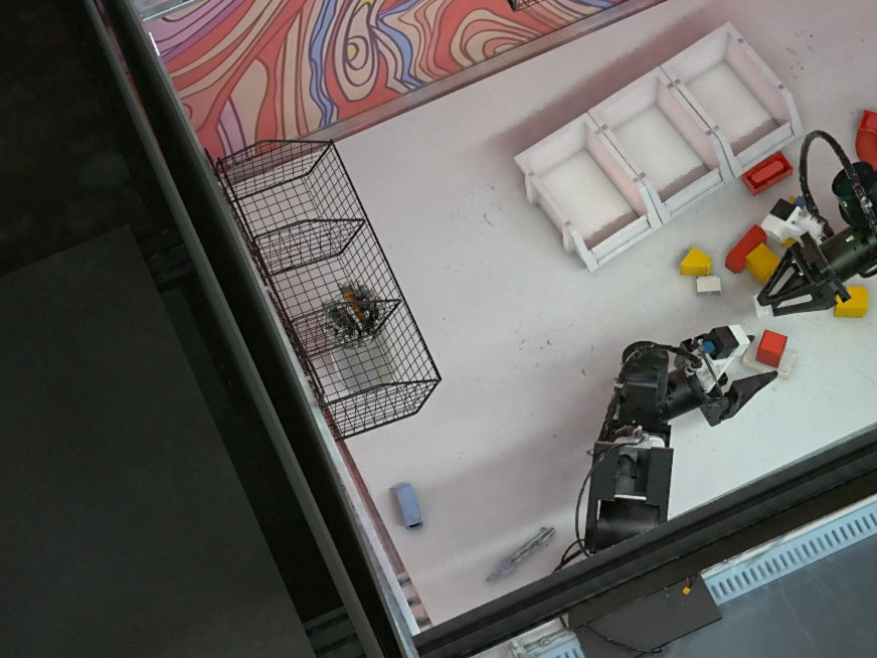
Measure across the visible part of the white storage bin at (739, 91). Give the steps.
Physical size ≈ 18.6 cm
Opposite edges: (699, 40), (774, 152)
Size in the image = √((774 - 699)² + (152 - 40)²) = 135 px
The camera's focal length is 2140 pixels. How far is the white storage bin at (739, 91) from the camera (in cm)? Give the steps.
Depth = focal length × physical size / size in the image = 2140 × 18.6 / 135 = 294.8 cm
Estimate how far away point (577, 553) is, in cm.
270.6
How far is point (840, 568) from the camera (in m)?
2.775
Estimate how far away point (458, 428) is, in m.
2.851
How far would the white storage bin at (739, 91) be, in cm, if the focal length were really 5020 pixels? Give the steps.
Depth = focal length × physical size / size in the image = 5020 × 18.6 / 135 = 691.6 cm
